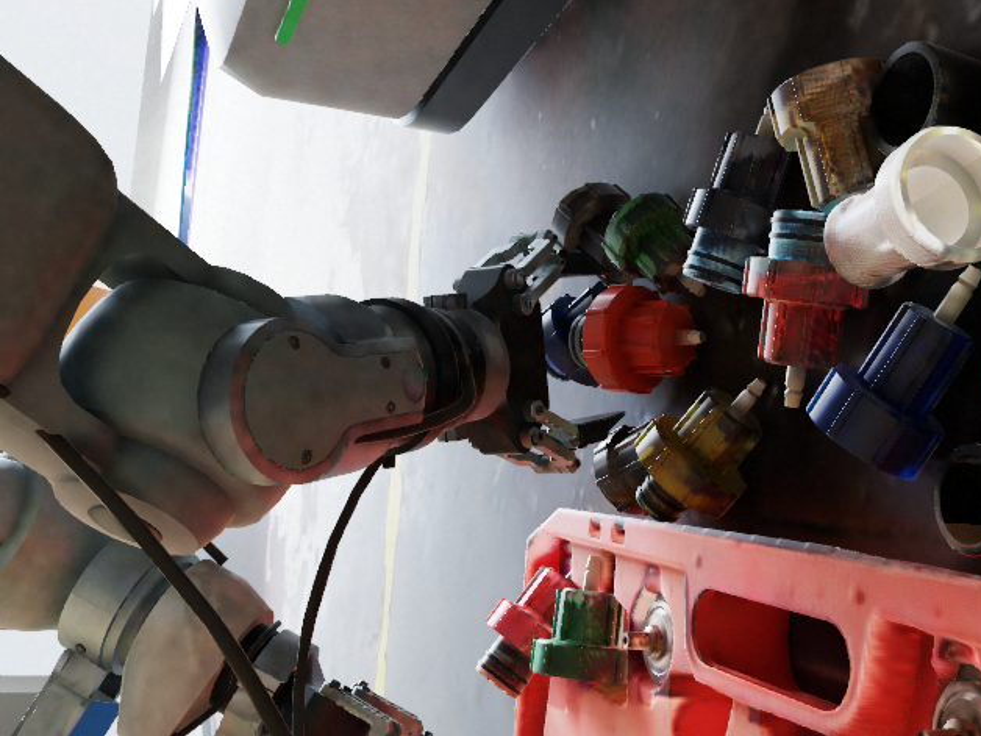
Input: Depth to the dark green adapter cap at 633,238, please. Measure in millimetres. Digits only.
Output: 718
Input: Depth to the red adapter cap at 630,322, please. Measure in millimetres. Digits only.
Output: 704
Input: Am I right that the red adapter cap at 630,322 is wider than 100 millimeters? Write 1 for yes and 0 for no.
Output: 0
